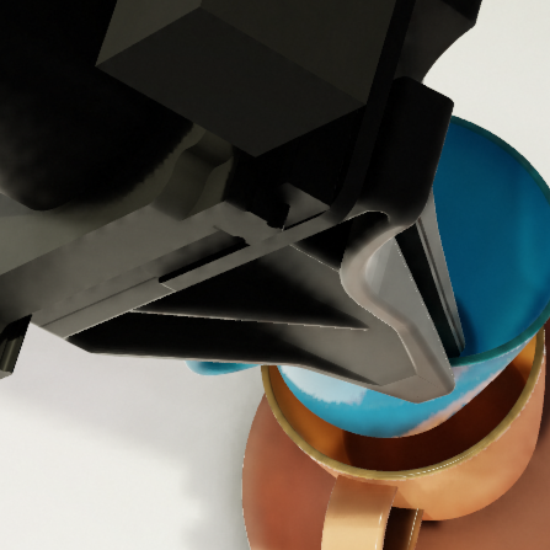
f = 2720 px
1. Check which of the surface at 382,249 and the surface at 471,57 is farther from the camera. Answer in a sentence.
The surface at 471,57 is further.
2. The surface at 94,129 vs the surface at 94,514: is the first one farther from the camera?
no
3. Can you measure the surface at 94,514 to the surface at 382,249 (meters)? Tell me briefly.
About 0.169 m apart.
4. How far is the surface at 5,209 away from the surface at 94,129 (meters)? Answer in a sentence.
They're about 0.039 m apart.
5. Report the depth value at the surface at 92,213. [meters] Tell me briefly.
Close to 0.408 m.
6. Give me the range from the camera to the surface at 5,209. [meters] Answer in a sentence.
The depth is 0.440 m.
